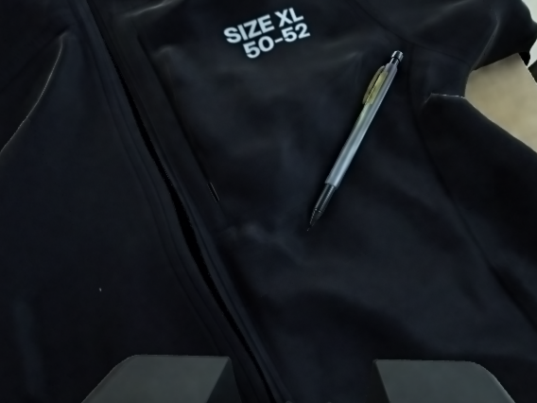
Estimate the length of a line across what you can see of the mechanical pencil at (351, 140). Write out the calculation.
Actual size ≈ 14.1 cm
Edge pixels: (309, 224), (396, 51)
Size in the image = √((396 - 309)² + (224 - 51)²) = 194 px
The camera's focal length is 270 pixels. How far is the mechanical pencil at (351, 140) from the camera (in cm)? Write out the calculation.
Depth = focal length · actual size / size in the image = 270 · 14.1 / 194 = 19.6 cm
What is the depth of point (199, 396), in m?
0.04
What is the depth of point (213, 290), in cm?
19.0
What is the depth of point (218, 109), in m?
0.18
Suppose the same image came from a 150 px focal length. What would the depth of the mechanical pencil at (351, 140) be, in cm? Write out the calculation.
Depth = focal length · actual size / size in the image = 150 · 14.1 / 194 = 10.9 cm
